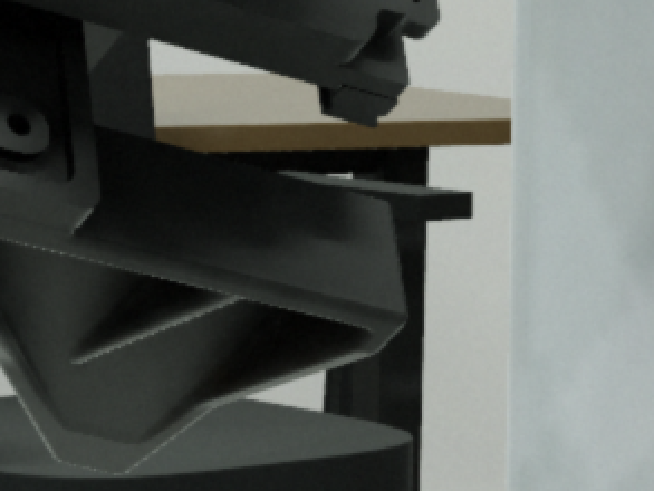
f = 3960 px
The point at (x=208, y=304) or the point at (x=543, y=297): which one is farther away from the camera? Tell me briefly.

The point at (x=543, y=297).

Which one is closer up, the point at (x=364, y=45) or the point at (x=630, y=12)? Tell me briefly.

Should be the point at (x=364, y=45).

i need the depth for the point at (x=623, y=190)
In centimeters, please. Tell me briefly.

Its depth is about 69.6 cm.

Quick one: depth of the point at (x=59, y=74) (centimeters)? Tell me briefly.

The camera is 52.2 cm from the point at (x=59, y=74).

Camera distance of the point at (x=614, y=476) (centimeters)? Tell me briefly.

About 70.4 cm.

